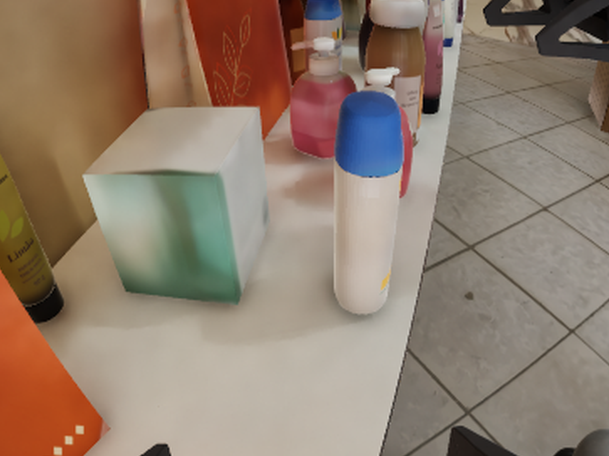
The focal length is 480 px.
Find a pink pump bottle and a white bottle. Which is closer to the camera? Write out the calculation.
Pink pump bottle: pixel (324, 101), depth ≈ 40.9 cm
White bottle: pixel (354, 243), depth ≈ 26.9 cm
Comparison: 26.9 < 40.9
Closer: white bottle
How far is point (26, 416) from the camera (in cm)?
20.7
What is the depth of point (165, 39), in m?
0.349
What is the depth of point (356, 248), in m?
0.271
